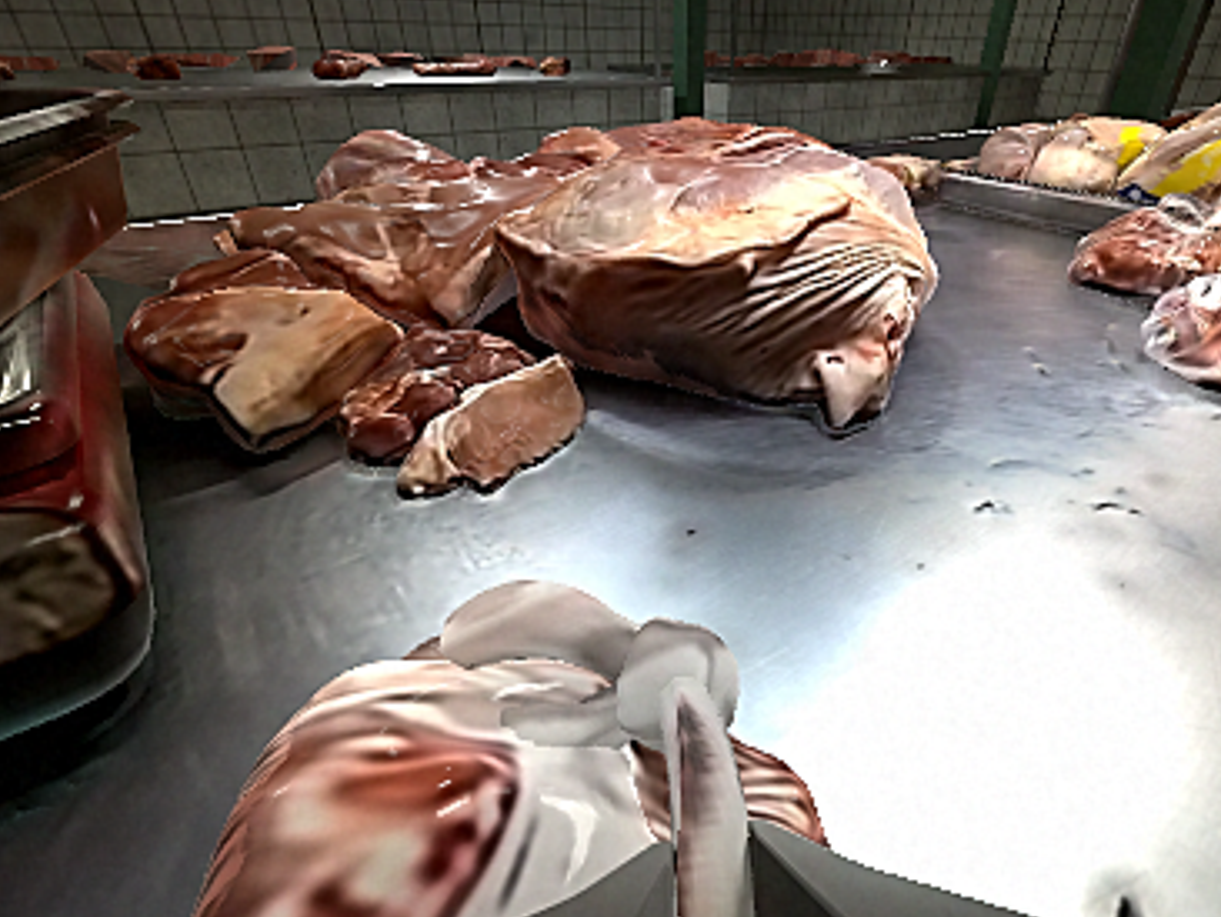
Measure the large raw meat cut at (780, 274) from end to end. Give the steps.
Actual size ≈ 25.7 cm
Edge pixels: (523, 207), (920, 311)
Size in the image = √((920 − 523)² + (311 − 207)²) = 410 px
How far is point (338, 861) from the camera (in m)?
0.094
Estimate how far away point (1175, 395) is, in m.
0.445
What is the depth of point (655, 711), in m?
0.113
